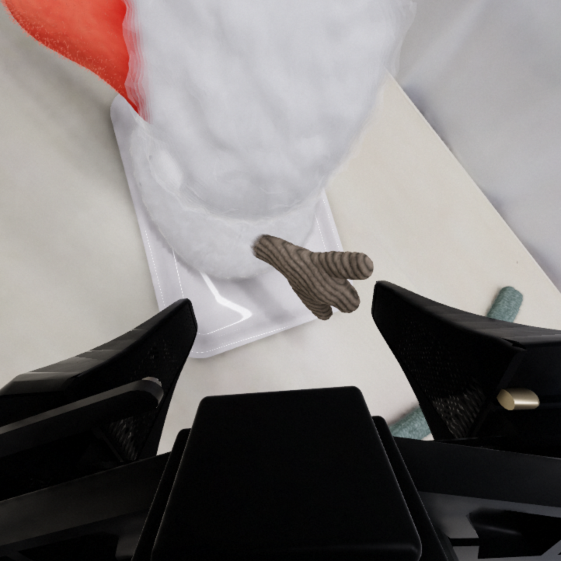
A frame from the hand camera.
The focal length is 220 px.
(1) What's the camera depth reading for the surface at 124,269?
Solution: Approx. 19.5 cm.
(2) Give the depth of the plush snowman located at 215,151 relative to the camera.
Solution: Approx. 6.5 cm.
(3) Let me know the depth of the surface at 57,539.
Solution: Approx. 3.4 cm.
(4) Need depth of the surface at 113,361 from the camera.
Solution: Approx. 6.6 cm.
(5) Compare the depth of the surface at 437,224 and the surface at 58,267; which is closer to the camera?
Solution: The surface at 58,267.
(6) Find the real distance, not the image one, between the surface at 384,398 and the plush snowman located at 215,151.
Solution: Approx. 30.0 cm.
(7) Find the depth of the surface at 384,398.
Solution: Approx. 26.3 cm.
